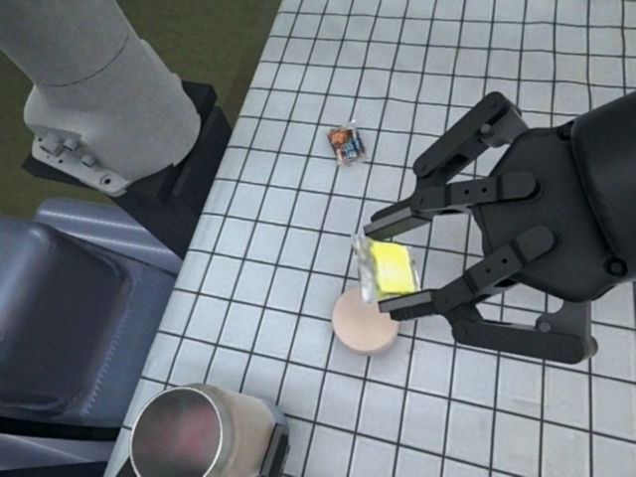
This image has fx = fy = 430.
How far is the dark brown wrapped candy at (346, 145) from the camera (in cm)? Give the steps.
Real span ≈ 3.5 cm
Endpoints: (334, 150), (361, 139)
Span in pixels = sqrt((361 - 334)^2 + (150 - 139)^2) = 29 px
Depth = focal length * real span / span in pixels = 430 * 3.5 / 29 = 51.9 cm
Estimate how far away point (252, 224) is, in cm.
48.9
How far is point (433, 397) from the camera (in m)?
0.39
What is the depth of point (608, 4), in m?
0.55
